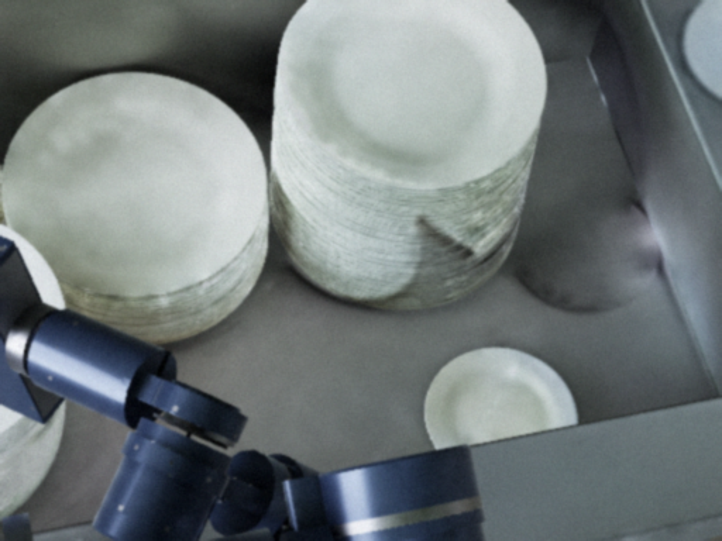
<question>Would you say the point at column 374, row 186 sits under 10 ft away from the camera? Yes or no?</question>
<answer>yes</answer>
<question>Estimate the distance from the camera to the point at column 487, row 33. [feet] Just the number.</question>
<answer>5.9</answer>
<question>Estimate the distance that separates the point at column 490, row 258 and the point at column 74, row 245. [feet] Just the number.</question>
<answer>1.3</answer>
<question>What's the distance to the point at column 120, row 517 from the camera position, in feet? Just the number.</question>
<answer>3.9</answer>
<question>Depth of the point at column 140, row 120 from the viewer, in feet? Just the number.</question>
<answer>6.0</answer>
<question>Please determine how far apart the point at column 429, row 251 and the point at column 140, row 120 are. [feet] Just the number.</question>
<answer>1.0</answer>
